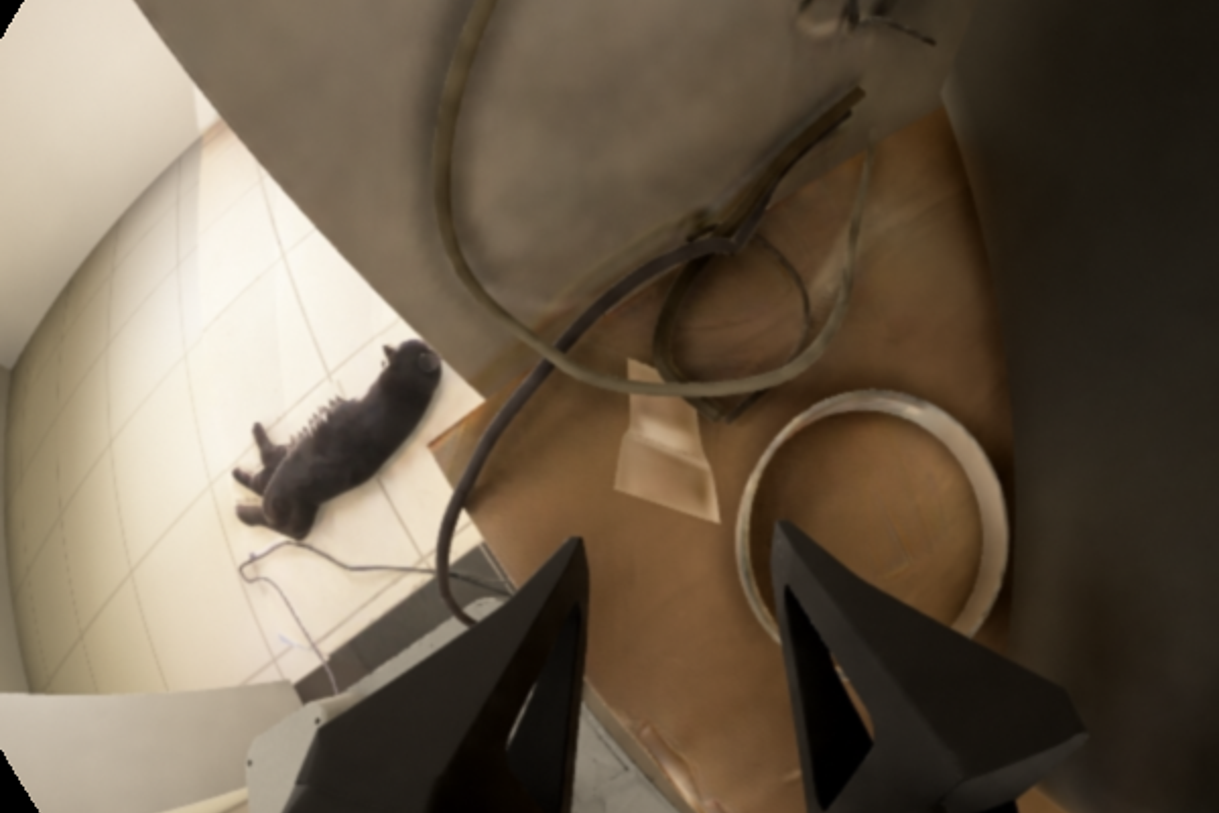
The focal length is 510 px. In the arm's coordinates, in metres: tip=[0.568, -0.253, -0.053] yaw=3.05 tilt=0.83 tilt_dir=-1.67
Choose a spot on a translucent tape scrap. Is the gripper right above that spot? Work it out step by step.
Translucent tape scrap: pixel (665, 476)
Spot straight below the gripper: (678, 556)
Error right in the image ≈ -0.003 m
Error up in the image ≈ 0.024 m
Image right, in the arm's axes = (cos(yaw), sin(yaw)) = (cos(3.05), sin(3.05)) = (-0.996, 0.091)
Image up, in the arm's axes = (-sin(yaw), cos(yaw)) = (-0.091, -0.996)
Move = error right × image right + error up × image up = -0.003 × (-0.996, 0.091) + 0.024 × (-0.091, -0.996) = (0.001, -0.024) m
New position = tip + move = (0.568, -0.253) + (0.001, -0.024) = (0.569, -0.277) m
Length of the move = √(0.001² + (-0.024)²) = 0.024 m
Lined up (within 0.02 m)? 0.024 ≥ 0.02, so no
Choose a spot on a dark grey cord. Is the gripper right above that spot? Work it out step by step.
Dark grey cord: pixel (604, 307)
Spot straight below the gripper: (678, 556)
Error right in the image ≈ -0.018 m
Error up in the image ≈ 0.069 m
Image right, in the arm's axes = (cos(yaw), sin(yaw)) = (cos(3.05), sin(3.05)) = (-0.996, 0.091)
Image up, in the arm's axes = (-sin(yaw), cos(yaw)) = (-0.091, -0.996)
Move = error right × image right + error up × image up = -0.018 × (-0.996, 0.091) + 0.069 × (-0.091, -0.996) = (0.012, -0.070) m
New position = tip + move = (0.568, -0.253) + (0.012, -0.070) = (0.580, -0.323) m
Length of the move = √(0.012² + (-0.070)²) = 0.071 m
Lined up (within 0.02 m)? 0.071 ≥ 0.02, so no
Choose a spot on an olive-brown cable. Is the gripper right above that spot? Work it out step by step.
Olive-brown cable: pixel (748, 200)
Spot straight below the gripper: (678, 556)
Error right in the image ≈ 0.031 m
Error up in the image ≈ 0.115 m
Image right, in the arm's axes = (cos(yaw), sin(yaw)) = (cos(3.05), sin(3.05)) = (-0.996, 0.091)
Image up, in the arm's axes = (-sin(yaw), cos(yaw)) = (-0.091, -0.996)
Move = error right × image right + error up × image up = 0.031 × (-0.996, 0.091) + 0.115 × (-0.091, -0.996) = (-0.041, -0.112) m
New position = tip + move = (0.568, -0.253) + (-0.041, -0.112) = (0.527, -0.365) m
Length of the move = √((-0.041)² + (-0.112)²) = 0.119 m
Lined up (within 0.02 m)? 0.119 ≥ 0.02, so no
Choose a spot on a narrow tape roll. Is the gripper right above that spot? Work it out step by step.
Narrow tape roll: pixel (994, 492)
Spot straight below the gripper: (678, 556)
Error right in the image ≈ 0.099 m
Error up in the image ≈ 0.008 m
Image right, in the arm's axes = (cos(yaw), sin(yaw)) = (cos(3.05), sin(3.05)) = (-0.996, 0.091)
Image up, in the arm's axes = (-sin(yaw), cos(yaw)) = (-0.091, -0.996)
Move = error right × image right + error up × image up = 0.099 × (-0.996, 0.091) + 0.008 × (-0.091, -0.996) = (-0.099, 0.001) m
New position = tip + move = (0.568, -0.253) + (-0.099, 0.001) = (0.469, -0.252) m
Length of the move = √((-0.099)² + 0.001²) = 0.099 m
Lined up (within 0.02 m)? 0.099 ≥ 0.02, so no
